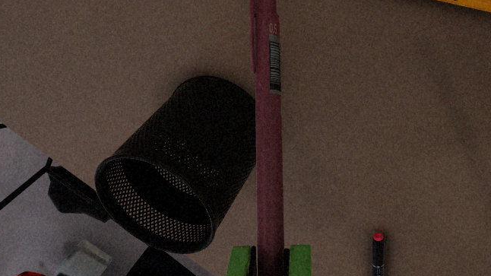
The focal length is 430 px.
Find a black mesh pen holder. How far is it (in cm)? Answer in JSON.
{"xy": [189, 113], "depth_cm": 27.5}
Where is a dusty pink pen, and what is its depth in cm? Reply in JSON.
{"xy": [267, 184], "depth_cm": 15.6}
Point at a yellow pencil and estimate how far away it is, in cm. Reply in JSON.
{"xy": [482, 4], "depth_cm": 21.9}
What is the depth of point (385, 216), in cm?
34.3
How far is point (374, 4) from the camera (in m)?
0.243
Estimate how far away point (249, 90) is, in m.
0.308
